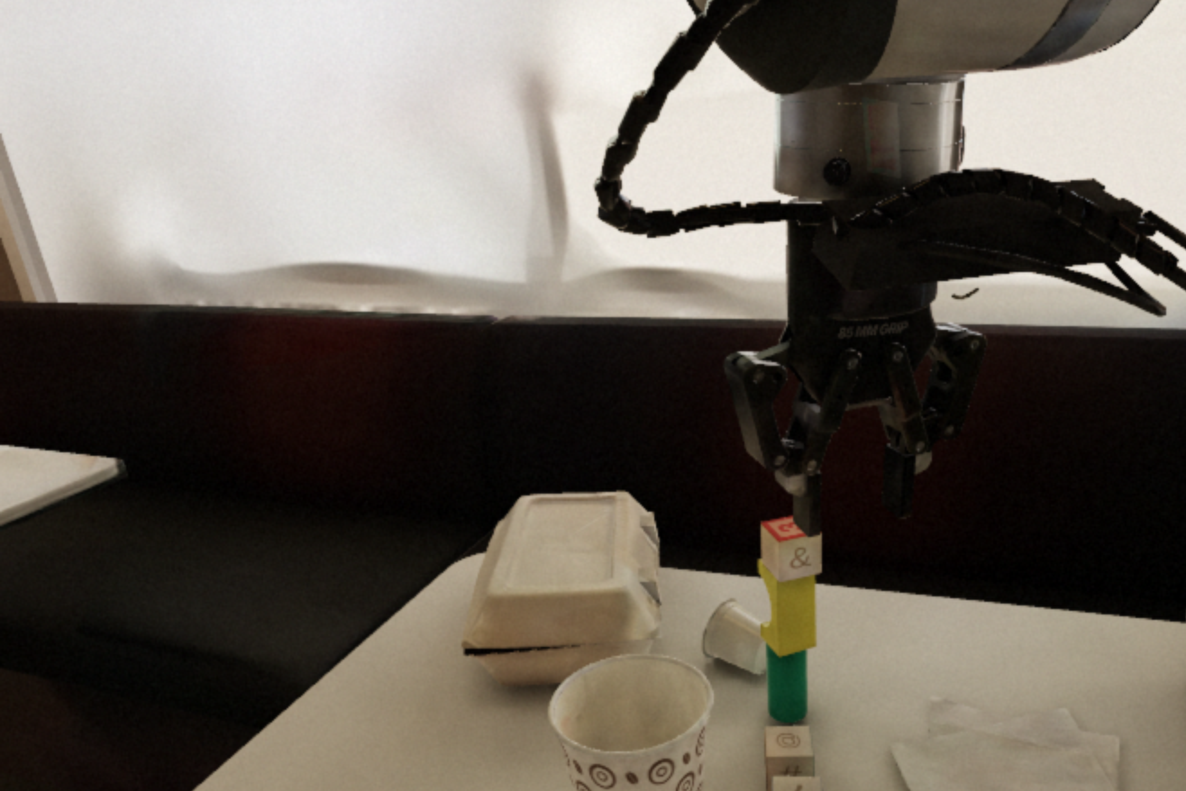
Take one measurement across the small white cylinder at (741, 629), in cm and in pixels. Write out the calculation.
Real size: about 4.0 cm
Edges: (730, 662), (747, 612)
Apparent size = sqrt((747 - 730)^2 + (662 - 612)^2) = 53 px
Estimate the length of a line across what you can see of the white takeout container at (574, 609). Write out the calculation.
Real size: about 14.7 cm
Edges: (474, 591), (659, 586)
Apparent size = sqrt((659 - 474)^2 + (591 - 586)^2) = 185 px
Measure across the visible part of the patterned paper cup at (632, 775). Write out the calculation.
Real size: about 7.3 cm
Edges: (567, 769), (702, 782)
Apparent size = sqrt((702 - 567)^2 + (782 - 769)^2) = 136 px
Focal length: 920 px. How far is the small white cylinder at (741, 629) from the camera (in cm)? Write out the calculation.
Depth = focal length * real size / apparent size = 920 * 4.0 / 53 = 69.4 cm
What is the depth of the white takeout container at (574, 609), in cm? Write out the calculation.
Depth = focal length * real size / apparent size = 920 * 14.7 / 185 = 73.1 cm
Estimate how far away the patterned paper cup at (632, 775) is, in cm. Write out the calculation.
Depth = focal length * real size / apparent size = 920 * 7.3 / 136 = 49.4 cm
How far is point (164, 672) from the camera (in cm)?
129.6
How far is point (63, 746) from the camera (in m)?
1.652
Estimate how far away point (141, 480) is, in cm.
188.6
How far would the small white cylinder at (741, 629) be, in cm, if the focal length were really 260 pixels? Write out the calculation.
Depth = focal length * real size / apparent size = 260 * 4.0 / 53 = 19.6 cm
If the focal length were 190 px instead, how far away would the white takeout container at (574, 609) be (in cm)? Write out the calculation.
Depth = focal length * real size / apparent size = 190 * 14.7 / 185 = 15.1 cm
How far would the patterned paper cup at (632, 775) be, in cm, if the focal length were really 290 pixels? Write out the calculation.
Depth = focal length * real size / apparent size = 290 * 7.3 / 136 = 15.6 cm
